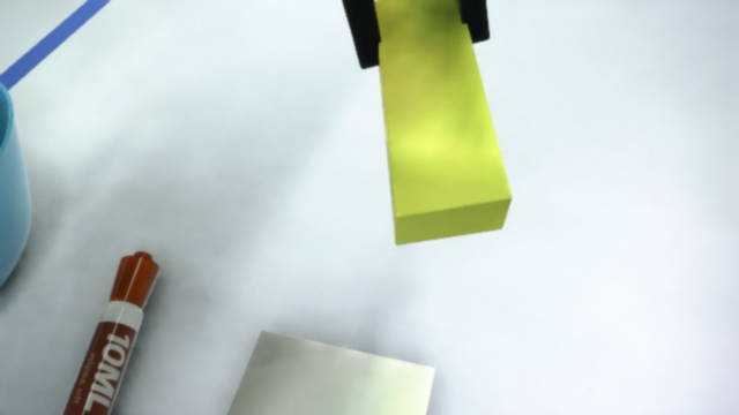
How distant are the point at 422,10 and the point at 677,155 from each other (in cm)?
17.8

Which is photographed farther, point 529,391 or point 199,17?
point 199,17

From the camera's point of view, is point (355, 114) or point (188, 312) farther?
point (355, 114)

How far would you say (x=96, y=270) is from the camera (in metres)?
0.281

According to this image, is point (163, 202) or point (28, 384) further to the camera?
point (163, 202)

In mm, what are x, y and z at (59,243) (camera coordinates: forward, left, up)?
(297, 169, -20)

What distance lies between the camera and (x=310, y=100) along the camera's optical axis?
334 mm

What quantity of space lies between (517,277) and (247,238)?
5.27 inches

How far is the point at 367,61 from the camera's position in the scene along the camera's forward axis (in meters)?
0.151

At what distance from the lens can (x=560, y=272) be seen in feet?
0.777

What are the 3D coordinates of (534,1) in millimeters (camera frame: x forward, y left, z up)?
(357, -108, 135)

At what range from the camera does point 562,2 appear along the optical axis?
35.1cm

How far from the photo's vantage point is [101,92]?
0.376 meters

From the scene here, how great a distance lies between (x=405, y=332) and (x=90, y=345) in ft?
0.444

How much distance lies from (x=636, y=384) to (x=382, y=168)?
15.4 cm

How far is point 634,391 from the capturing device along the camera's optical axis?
0.665ft

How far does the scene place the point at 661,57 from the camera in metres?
0.306
